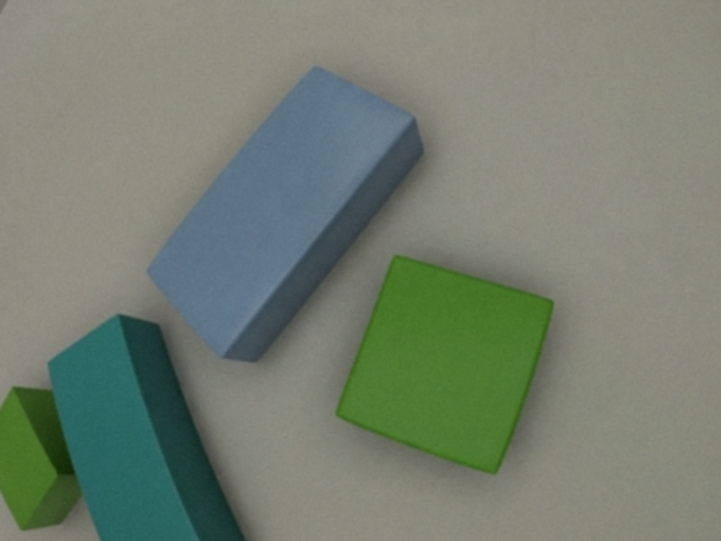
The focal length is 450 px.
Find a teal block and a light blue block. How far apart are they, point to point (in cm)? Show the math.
Teal block: at (149, 520), depth: about 7.0 cm
Light blue block: at (317, 168), depth: about 8.4 cm
Gap across the image: about 7.6 cm
Depth gap = 8.4 - 7.0 = 1.4 cm
Straight-line distance = sqrt(gap across the image^2 + depth gap^2) = sqrt(7.6^2 + 1.4^2) = 7.7 cm
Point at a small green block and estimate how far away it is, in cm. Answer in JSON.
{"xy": [411, 375], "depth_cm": 6.7}
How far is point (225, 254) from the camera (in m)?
0.084
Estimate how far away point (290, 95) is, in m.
0.092
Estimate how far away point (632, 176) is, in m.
0.080
